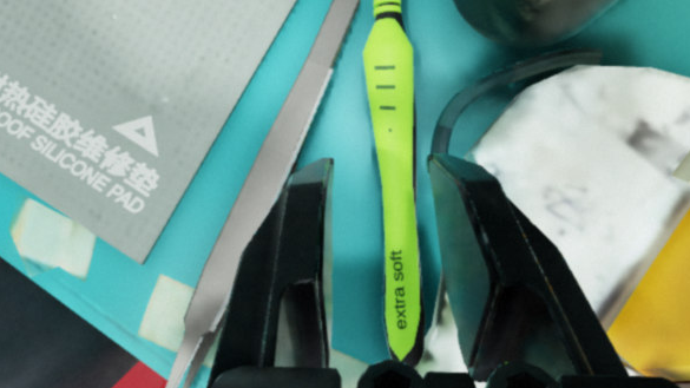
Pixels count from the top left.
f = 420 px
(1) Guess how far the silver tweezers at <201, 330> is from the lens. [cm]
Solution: Looking through the camera, the silver tweezers at <201, 330> is about 13.2 cm away.
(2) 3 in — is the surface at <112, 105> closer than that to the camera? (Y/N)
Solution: N
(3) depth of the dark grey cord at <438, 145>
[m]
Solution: The dark grey cord at <438, 145> is at a depth of 0.150 m.
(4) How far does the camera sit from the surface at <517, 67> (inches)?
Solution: In this image, the depth of the surface at <517, 67> is roughly 5.9 in.
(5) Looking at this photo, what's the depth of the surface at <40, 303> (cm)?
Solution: In this image, the depth of the surface at <40, 303> is roughly 20.2 cm.
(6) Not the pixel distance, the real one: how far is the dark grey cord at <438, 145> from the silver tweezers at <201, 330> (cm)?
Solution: A string stretched from the dark grey cord at <438, 145> to the silver tweezers at <201, 330> would measure 10.1 cm.
